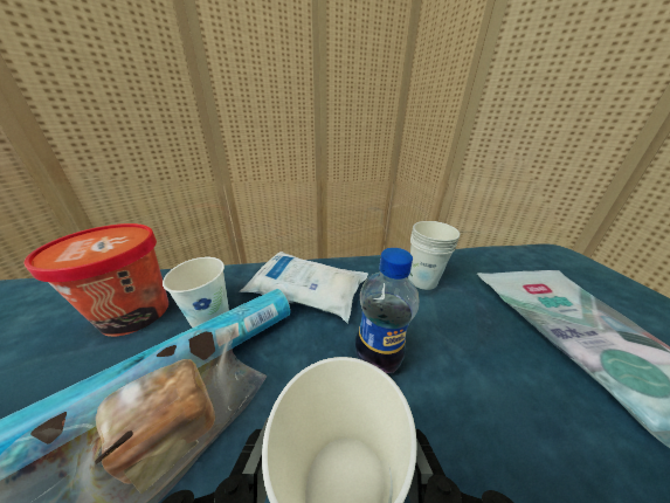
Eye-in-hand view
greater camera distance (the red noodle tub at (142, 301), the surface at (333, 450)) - the red noodle tub at (142, 301)
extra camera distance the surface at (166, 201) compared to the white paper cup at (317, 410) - 74 centimeters
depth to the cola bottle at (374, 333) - 25 centimeters
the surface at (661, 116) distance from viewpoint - 62 centimeters
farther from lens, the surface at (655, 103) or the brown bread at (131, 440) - the surface at (655, 103)
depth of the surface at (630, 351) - 28 centimeters
